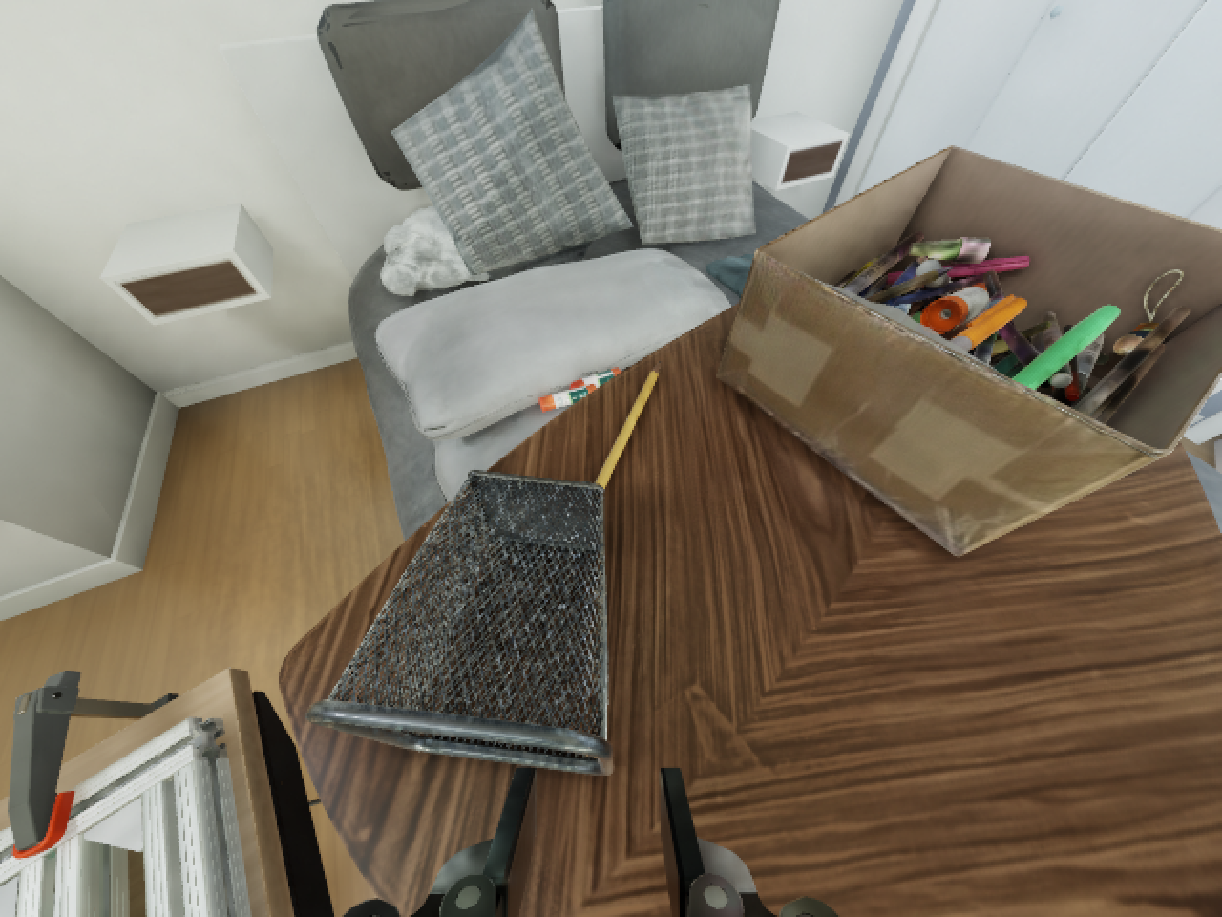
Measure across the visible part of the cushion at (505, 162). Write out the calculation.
Real size ≈ 42.6 cm
Edge pixels: (433, 202), (576, 124)
Size in pixels = √((576 − 433)² + (202 − 124)²) = 163 px
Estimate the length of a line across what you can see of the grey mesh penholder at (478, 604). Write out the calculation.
Real size ≈ 13.6 cm
Edge pixels: (458, 756), (496, 472)
Size in pixels = √((496 − 458)² + (756 − 472)²) = 287 px
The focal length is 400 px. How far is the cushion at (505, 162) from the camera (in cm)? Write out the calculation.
Depth = focal length × real size / size in pixels = 400 × 42.6 / 163 = 104.5 cm
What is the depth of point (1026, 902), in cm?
16.1
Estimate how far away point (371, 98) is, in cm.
107.4
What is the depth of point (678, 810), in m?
0.12
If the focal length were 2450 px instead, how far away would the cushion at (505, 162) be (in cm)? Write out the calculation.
Depth = focal length × real size / size in pixels = 2450 × 42.6 / 163 = 640.3 cm
